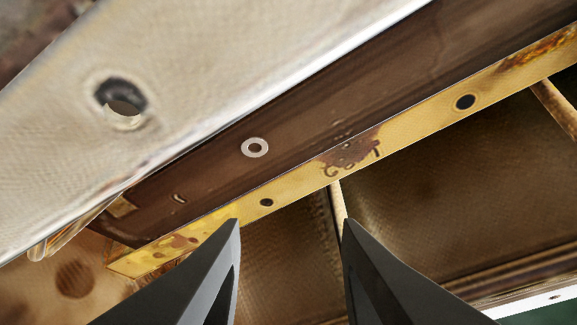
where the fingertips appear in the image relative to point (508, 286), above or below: above
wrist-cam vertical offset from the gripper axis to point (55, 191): 1.2 cm up
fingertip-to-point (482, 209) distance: 27.5 cm
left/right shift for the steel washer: 3.5 cm to the left
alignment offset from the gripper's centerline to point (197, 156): 7.9 cm to the left, 7.1 cm down
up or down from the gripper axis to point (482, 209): down
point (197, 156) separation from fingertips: 20.9 cm
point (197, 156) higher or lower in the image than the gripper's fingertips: higher
